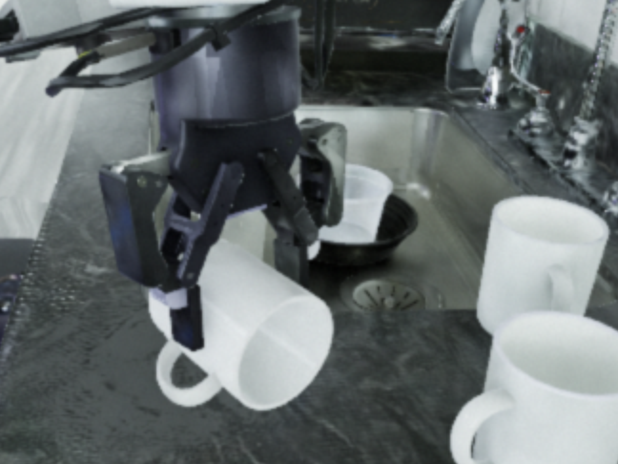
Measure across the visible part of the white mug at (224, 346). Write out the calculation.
Real span ≈ 8.7 cm
Endpoints: (185, 406), (275, 269)
Span in the image = √((275 - 185)² + (406 - 269)²) = 164 px
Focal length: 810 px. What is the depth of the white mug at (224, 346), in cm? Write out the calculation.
Depth = focal length × real span / span in the image = 810 × 8.7 / 164 = 43.0 cm
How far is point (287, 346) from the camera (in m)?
0.473
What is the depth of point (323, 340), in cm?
45.6
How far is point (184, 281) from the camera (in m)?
0.407
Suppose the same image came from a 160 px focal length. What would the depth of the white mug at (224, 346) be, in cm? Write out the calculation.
Depth = focal length × real span / span in the image = 160 × 8.7 / 164 = 8.5 cm
